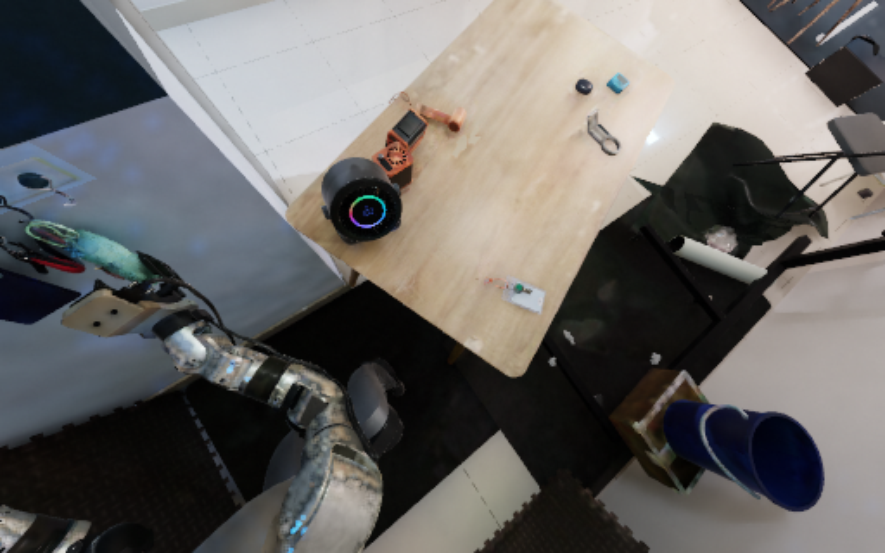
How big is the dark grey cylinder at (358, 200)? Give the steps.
Real size ≈ 15.4 cm
Endpoints: (325, 217), (392, 183)
Size in the image = √((392 - 325)² + (217 - 183)²) = 75 px
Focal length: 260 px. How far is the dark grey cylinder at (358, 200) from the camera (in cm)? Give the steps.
Distance = focal length · real size / size in the image = 260 · 15.4 / 75 = 53.4 cm
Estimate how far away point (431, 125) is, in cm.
75.7
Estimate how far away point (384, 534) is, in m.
1.135
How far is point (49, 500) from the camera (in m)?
0.747
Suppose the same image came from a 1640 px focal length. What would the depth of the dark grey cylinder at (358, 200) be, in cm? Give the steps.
Distance = focal length · real size / size in the image = 1640 · 15.4 / 75 = 336.7 cm
